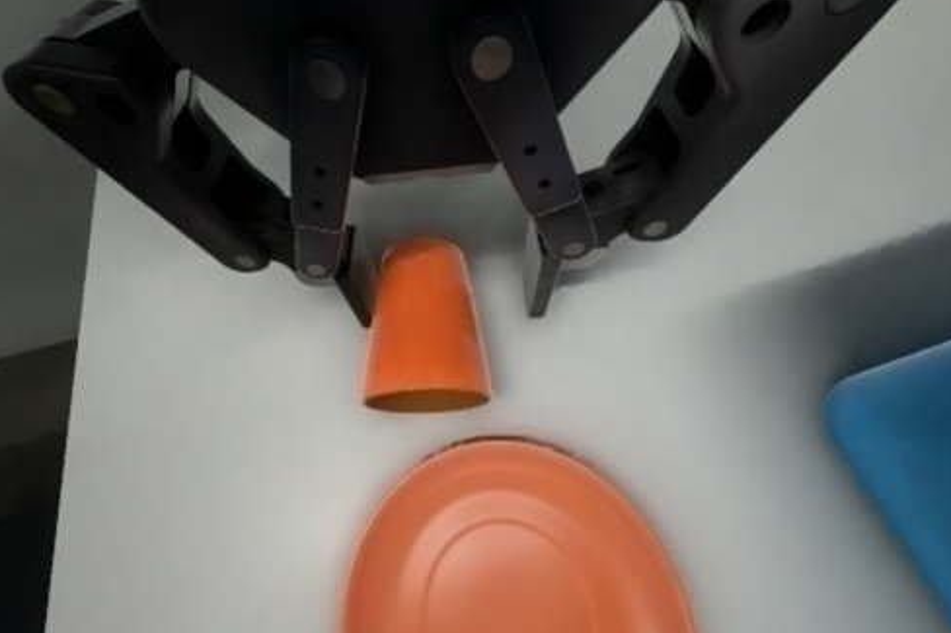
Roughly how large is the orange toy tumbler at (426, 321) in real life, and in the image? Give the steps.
Actual size ≈ 6.3 cm
Opposite edges: (426, 237), (426, 412)
Size in the image = 412 - 237 = 175 px
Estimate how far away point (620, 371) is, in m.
0.133
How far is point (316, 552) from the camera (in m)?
0.123
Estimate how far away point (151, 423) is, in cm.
14.4
